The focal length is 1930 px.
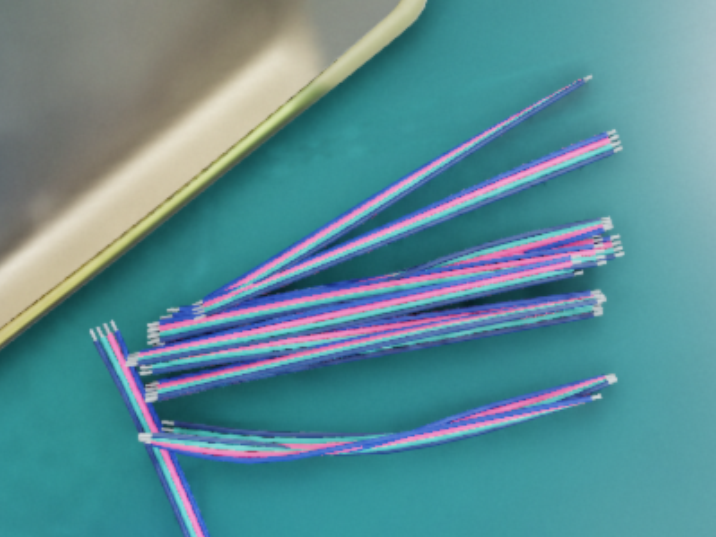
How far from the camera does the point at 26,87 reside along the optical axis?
422 mm

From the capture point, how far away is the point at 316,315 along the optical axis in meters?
0.409

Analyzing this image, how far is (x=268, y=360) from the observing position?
0.408 meters

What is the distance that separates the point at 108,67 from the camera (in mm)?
421

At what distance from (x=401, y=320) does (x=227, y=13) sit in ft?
0.253

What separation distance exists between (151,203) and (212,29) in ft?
0.132

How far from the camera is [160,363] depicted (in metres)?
0.410

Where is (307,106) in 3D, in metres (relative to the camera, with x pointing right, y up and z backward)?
(-0.011, 0.035, -0.421)

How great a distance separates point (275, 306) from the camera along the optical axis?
41.3 cm

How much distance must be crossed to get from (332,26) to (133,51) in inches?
1.72

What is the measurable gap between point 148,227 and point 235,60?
1.60 inches

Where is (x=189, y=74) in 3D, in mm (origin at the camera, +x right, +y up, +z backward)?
(-36, 42, -419)

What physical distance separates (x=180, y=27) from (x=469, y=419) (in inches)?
4.15

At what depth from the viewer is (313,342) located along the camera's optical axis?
40.8cm

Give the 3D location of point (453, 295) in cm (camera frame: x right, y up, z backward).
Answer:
(2.0, -0.6, -40.7)

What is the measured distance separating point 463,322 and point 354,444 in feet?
0.113

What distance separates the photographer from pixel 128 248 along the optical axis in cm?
41.9

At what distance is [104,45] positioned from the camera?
42.2 cm
